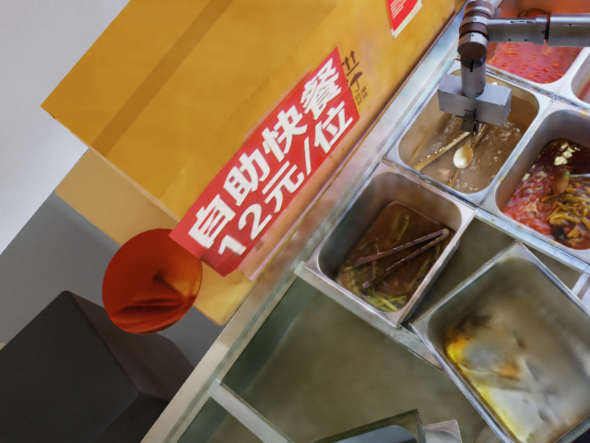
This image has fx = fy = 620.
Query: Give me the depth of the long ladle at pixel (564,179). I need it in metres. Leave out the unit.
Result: 1.40
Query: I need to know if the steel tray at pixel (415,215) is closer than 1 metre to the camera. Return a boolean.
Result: False
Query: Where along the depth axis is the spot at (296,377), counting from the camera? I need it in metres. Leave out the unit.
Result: 1.51
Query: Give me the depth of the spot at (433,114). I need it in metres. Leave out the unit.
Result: 1.58
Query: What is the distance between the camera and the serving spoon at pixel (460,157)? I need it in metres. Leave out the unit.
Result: 1.42
